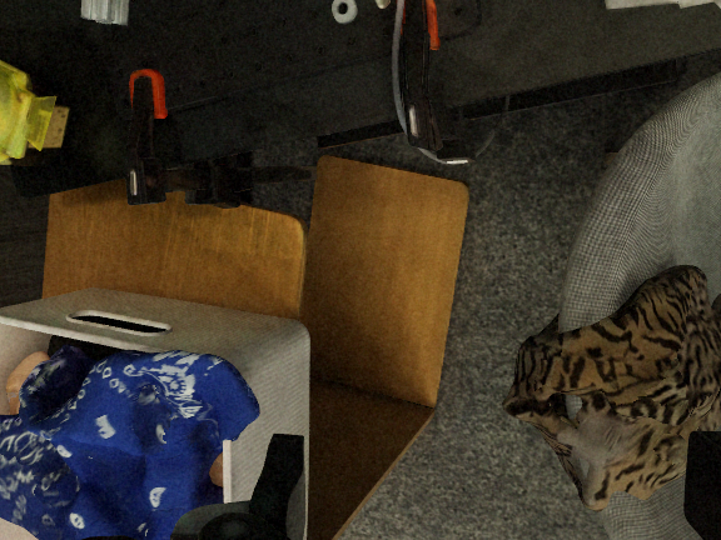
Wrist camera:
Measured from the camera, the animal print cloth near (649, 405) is 40 centimeters away.
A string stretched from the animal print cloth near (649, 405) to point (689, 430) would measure 6 centimeters.
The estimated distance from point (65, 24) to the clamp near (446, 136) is 34 centimeters.
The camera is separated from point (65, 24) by 58 centimeters.
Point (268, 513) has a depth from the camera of 12 centimeters.
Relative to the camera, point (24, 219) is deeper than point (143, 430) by 38 centimeters.
